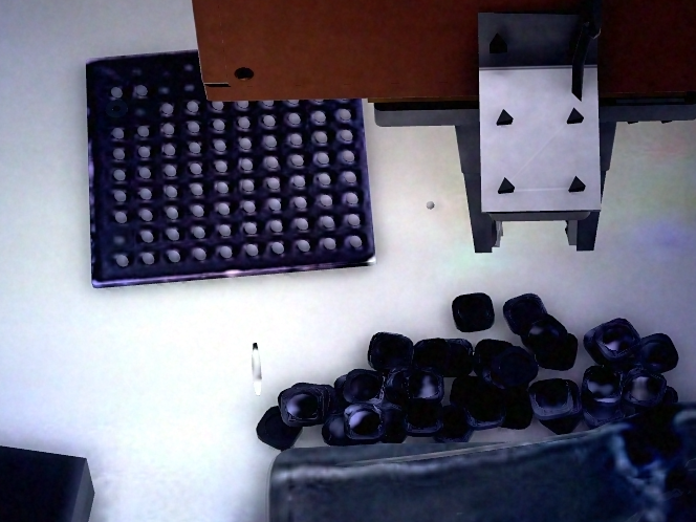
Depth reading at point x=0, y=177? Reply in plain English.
About 88.3cm.
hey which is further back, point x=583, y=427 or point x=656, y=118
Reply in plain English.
Point x=583, y=427.
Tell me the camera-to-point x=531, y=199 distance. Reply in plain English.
The camera is 68.9cm from point x=531, y=199.
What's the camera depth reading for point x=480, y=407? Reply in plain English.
Its depth is about 82.9cm.
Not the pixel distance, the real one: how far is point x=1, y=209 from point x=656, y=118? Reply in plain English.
Close to 23.5cm.
